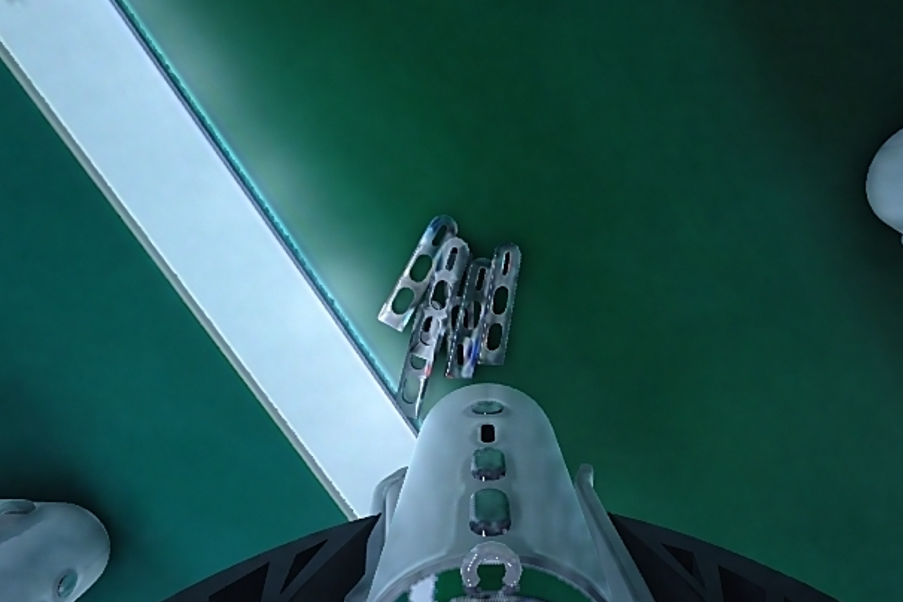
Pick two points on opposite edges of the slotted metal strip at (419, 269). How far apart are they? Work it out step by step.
Real span: about 4.5 cm
Endpoints: (389, 324), (449, 216)
Apparent span = sqrt((449 - 389)^2 + (324 - 216)^2) = 124 px
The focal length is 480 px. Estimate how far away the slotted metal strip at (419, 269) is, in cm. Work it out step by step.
Distance from the camera = focal length * real span / apparent span = 480 * 4.5 / 124 = 17.4 cm
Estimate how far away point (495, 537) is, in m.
0.067
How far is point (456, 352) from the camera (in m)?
0.178
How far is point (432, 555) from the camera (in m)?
0.065
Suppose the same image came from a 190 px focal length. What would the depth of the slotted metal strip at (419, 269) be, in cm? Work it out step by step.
Distance from the camera = focal length * real span / apparent span = 190 * 4.5 / 124 = 6.9 cm
